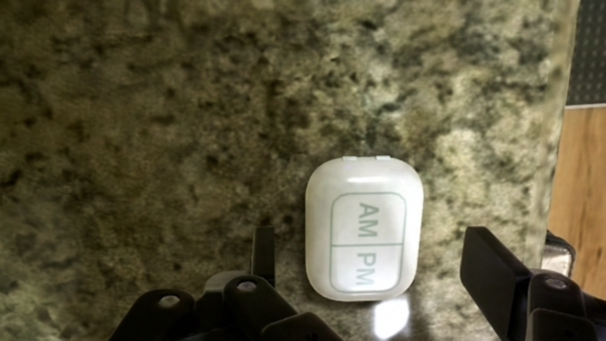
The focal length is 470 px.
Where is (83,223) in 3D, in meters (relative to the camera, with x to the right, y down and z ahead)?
(-0.089, 0.022, 0.191)

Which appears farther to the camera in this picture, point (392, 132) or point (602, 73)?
point (602, 73)

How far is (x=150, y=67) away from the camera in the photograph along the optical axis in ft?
0.558

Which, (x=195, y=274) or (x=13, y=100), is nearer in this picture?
(x=13, y=100)

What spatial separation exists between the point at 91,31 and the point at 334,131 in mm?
94

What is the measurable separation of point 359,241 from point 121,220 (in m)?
0.097

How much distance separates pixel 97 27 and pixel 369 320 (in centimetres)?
16.5

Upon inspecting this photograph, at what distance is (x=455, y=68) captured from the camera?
0.175 metres

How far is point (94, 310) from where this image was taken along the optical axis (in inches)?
8.12

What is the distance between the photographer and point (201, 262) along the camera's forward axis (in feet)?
0.656

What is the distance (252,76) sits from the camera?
17.3 cm

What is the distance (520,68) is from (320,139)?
79 mm

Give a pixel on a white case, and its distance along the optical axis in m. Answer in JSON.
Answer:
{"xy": [353, 250], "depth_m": 0.176}

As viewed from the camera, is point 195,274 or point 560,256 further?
point 560,256

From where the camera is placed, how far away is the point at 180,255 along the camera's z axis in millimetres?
198

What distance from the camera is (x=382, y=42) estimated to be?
17.1cm

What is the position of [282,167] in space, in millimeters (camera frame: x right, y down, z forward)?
(-8, -1, 186)

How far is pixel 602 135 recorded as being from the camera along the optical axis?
48.39 inches
